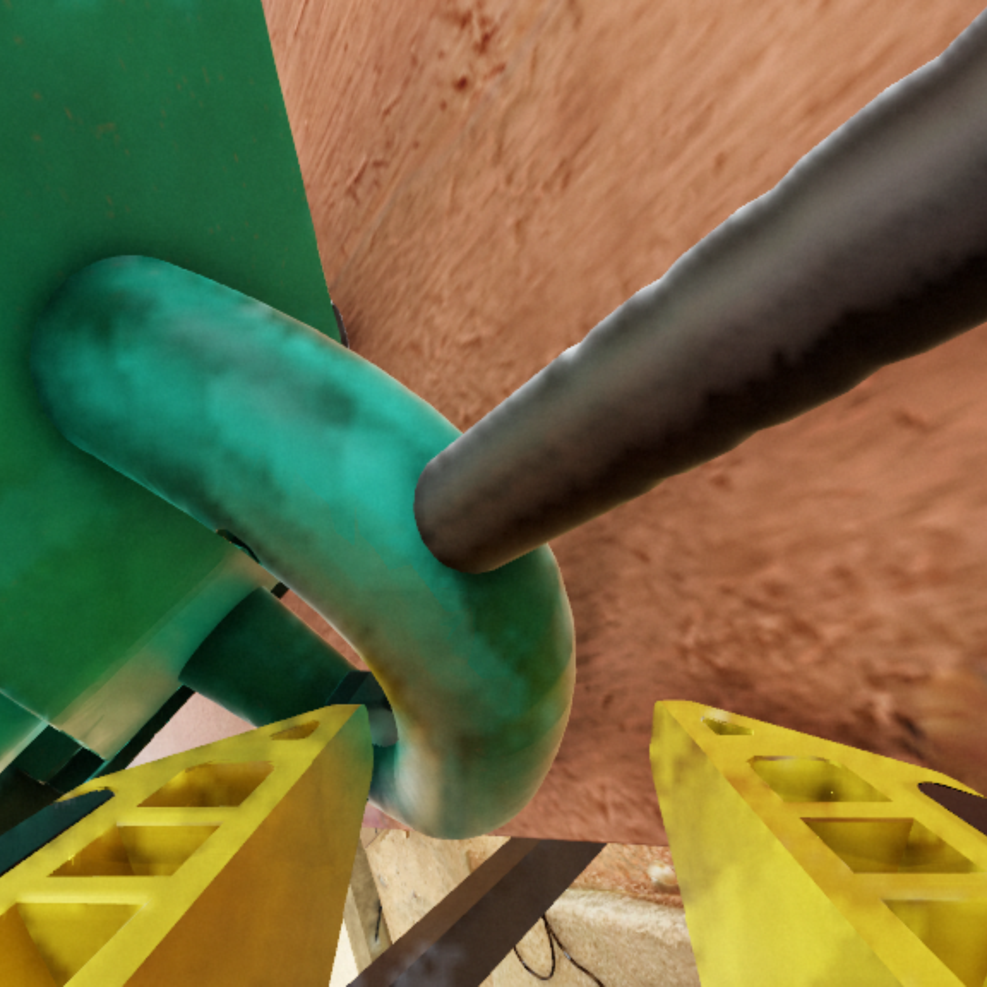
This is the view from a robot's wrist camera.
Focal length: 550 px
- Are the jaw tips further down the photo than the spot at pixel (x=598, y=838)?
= no
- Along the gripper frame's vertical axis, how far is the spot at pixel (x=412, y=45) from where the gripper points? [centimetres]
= up: 11.9
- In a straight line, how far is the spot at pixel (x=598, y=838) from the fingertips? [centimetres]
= 5.3
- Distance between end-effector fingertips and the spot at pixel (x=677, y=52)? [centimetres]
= 10.9
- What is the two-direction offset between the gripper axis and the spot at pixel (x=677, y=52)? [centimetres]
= right: 2.5; up: 10.2
